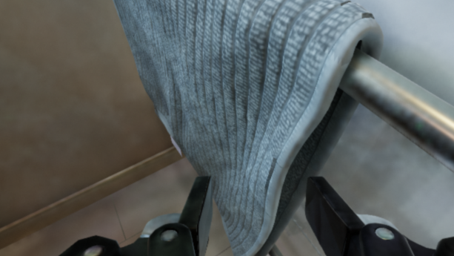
> What is the depth gap between the gripper fingertips and the towel at (241, 116), along the approach direction only? (in centimetres)
3.6 cm.
> I'm aiming for the spot at pixel (279, 246): left or right from here?
Right.
> The spot at pixel (181, 110): how far above or below the gripper axis, as the wrist camera sees it? (in centimetres)
Up by 0.4 cm.
> The spot at pixel (181, 110) is on the left or the right of the end effector?
Left.
> pointing at the towel at (241, 116): required horizontal and vertical move
(in centimetres)
Left by 0.7 cm, then up by 2.9 cm.
> How should I move — left/right, up/down — so the gripper aims at the spot at pixel (236, 244)? (in centimetres)
Left by 0.8 cm, then down by 14.9 cm.
